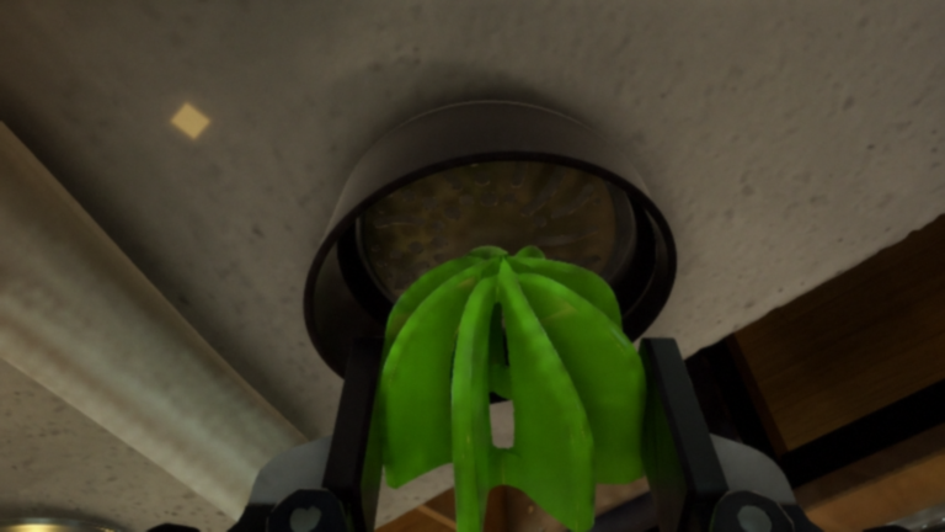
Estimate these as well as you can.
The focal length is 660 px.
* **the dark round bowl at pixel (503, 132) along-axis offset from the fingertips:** 0.02 m
